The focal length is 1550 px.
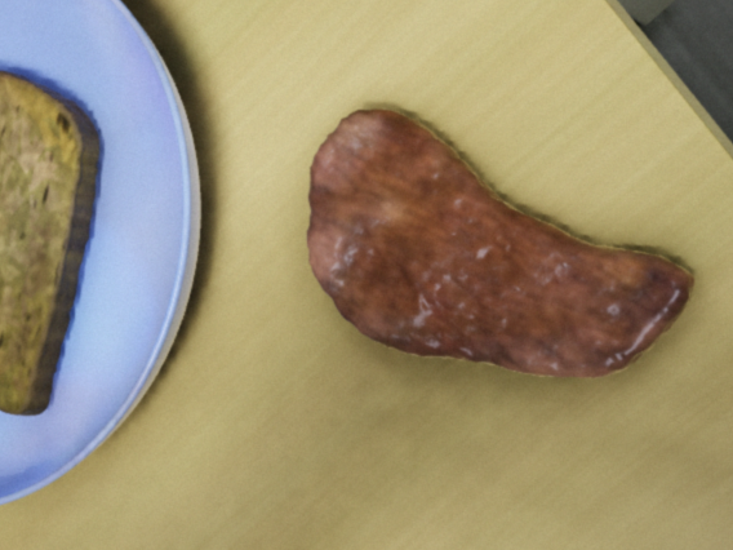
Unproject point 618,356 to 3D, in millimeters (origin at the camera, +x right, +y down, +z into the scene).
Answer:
(75, 24, 464)

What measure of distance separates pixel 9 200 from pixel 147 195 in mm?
53

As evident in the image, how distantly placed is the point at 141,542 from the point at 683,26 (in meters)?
0.80

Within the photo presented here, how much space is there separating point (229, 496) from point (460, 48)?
174mm

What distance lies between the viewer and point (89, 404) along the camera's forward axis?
564 mm

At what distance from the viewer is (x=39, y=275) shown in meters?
0.56

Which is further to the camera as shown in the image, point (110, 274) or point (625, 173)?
point (110, 274)

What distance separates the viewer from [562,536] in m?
0.49

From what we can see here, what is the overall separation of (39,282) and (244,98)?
0.327ft

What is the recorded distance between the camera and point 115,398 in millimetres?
555

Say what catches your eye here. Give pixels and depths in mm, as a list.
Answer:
- steak (434, 266): 495 mm

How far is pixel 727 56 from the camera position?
1.21m

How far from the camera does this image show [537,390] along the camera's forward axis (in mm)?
493

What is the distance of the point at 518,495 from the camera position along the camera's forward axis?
19.43 inches

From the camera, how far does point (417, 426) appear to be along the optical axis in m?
0.51

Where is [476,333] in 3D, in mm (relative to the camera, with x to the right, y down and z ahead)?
(35, 18, 489)

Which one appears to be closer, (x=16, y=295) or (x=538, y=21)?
(x=538, y=21)
